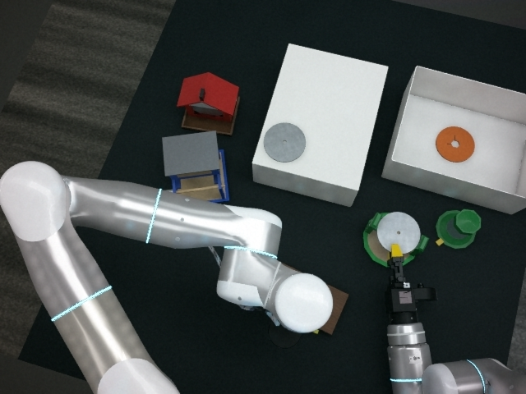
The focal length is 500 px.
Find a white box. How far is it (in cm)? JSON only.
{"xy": [339, 122], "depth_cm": 130.6}
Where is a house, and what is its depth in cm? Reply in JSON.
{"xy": [219, 90], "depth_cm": 136.4}
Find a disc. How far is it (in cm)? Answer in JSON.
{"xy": [413, 235], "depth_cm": 126.8}
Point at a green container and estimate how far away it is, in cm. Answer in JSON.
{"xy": [452, 228], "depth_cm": 130.8}
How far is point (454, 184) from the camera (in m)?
1.29
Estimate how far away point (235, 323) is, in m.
1.31
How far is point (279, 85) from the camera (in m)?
1.34
